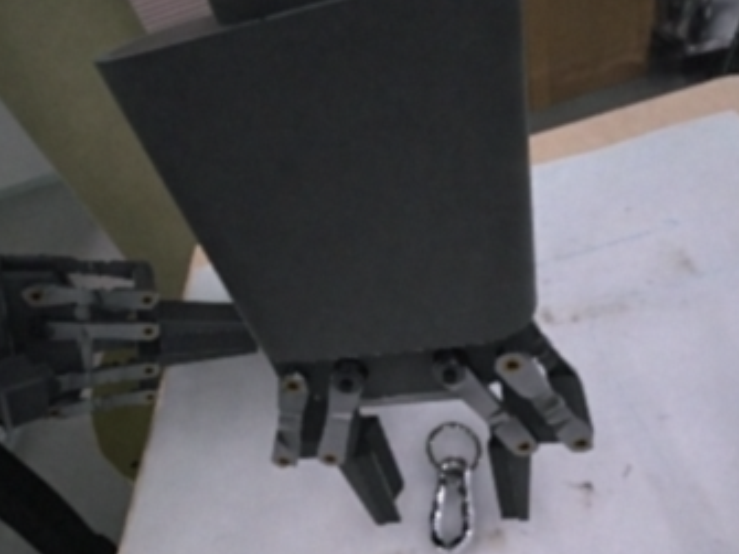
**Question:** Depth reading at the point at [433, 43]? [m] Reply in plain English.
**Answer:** The scene depth at the point at [433, 43] is 0.104m.

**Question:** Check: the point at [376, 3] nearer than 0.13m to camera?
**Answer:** yes

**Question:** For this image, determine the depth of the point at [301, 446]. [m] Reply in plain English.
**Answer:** The distance between the lens and the point at [301, 446] is 0.205m.

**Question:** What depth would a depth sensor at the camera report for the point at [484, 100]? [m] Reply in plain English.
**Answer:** The z-distance from the camera to the point at [484, 100] is 0.111m.

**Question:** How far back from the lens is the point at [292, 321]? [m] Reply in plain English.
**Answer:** The depth of the point at [292, 321] is 0.154m.

